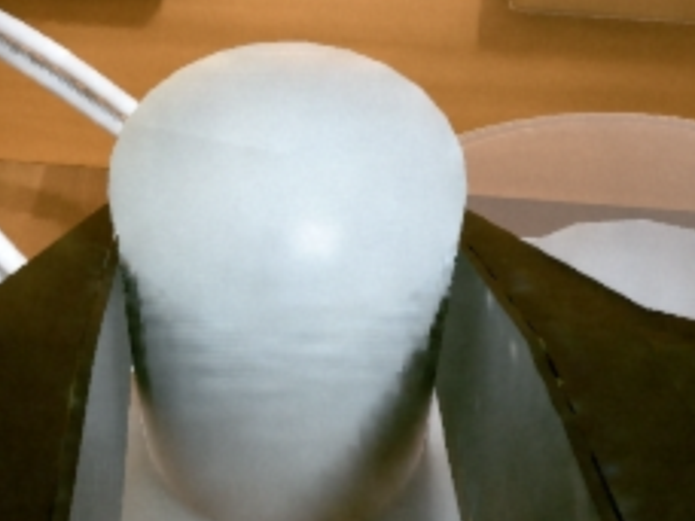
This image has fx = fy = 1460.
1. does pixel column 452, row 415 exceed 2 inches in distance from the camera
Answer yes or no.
yes
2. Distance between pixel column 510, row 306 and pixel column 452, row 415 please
0.7 inches
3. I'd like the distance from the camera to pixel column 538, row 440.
2.6 inches
